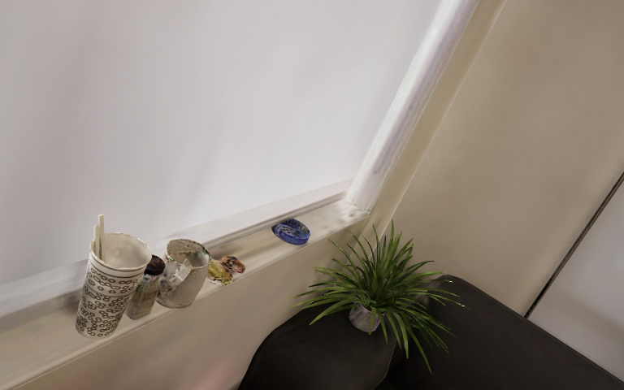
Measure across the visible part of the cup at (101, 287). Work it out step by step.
Real size ≈ 16.7 cm
Endpoints: (79, 333), (128, 234)
Size in the image = √((128 - 79)² + (333 - 234)²) = 110 px
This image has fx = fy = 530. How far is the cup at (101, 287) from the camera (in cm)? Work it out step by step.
Distance from the camera = focal length × real size / size in the image = 530 × 16.7 / 110 = 80.5 cm
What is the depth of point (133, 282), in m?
0.785
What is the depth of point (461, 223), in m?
1.919
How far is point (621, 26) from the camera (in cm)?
159.3
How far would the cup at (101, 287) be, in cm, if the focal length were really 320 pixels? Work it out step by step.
Distance from the camera = focal length × real size / size in the image = 320 × 16.7 / 110 = 48.6 cm
